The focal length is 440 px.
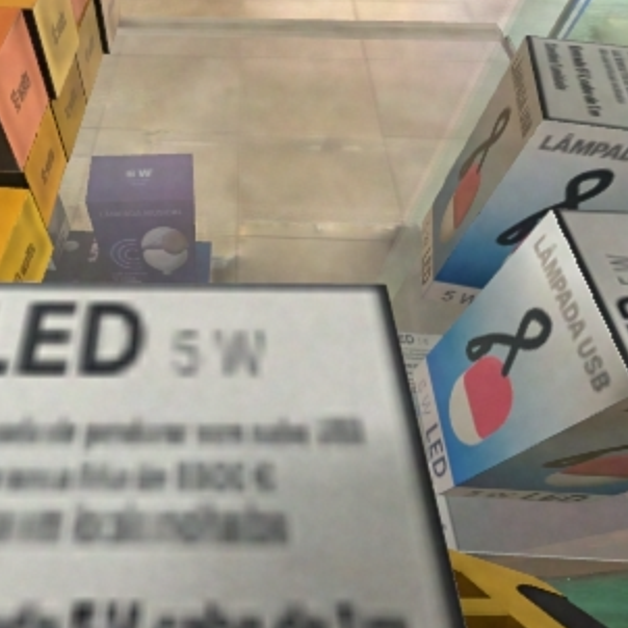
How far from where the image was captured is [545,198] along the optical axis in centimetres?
20.4

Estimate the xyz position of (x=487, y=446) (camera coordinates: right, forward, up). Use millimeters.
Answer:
(53, 163, -47)

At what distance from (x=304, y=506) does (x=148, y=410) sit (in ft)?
0.066

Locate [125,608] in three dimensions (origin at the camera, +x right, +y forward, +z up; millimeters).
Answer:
(-18, 35, -28)

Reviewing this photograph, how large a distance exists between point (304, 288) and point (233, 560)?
0.035 metres

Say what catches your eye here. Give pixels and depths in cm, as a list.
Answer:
- white led bulb box [223, 591]: 3.8 cm

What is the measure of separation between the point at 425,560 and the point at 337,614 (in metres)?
0.010

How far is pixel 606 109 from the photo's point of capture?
18.9 cm

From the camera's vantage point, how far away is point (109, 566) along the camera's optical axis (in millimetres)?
36

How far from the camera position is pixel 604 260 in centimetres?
14.1

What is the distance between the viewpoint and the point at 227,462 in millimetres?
45

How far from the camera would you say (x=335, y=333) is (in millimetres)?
58

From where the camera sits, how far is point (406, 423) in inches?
2.10

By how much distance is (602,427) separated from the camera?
0.133 metres

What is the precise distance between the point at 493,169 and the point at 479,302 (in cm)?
6.1
